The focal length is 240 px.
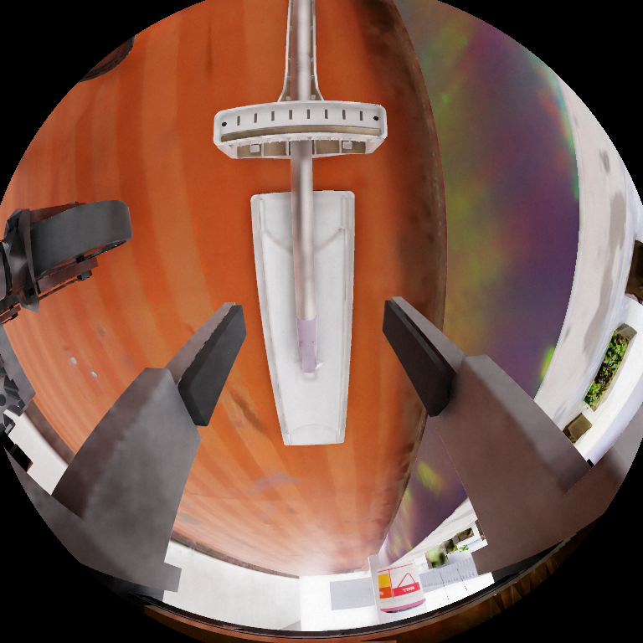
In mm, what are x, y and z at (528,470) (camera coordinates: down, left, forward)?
(21, -29, 19)

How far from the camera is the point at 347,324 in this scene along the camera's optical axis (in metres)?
0.300

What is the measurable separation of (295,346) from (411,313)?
24.3 cm

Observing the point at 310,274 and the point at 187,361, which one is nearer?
the point at 187,361

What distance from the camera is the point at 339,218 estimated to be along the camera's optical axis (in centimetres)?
24.2

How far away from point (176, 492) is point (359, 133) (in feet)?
0.762

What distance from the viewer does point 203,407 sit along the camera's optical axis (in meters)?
0.045

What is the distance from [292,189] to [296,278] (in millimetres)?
93

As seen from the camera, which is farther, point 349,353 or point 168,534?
point 349,353

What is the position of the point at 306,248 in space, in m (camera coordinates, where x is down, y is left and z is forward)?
(-0.074, 0.016, 0.229)

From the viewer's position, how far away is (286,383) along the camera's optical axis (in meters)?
0.330

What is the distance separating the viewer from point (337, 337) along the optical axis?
11.86 inches

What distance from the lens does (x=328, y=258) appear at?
0.840 ft

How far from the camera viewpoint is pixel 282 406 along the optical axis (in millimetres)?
351

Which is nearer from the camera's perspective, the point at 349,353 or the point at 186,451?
the point at 186,451

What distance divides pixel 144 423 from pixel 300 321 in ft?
0.775

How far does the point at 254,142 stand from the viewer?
152 millimetres
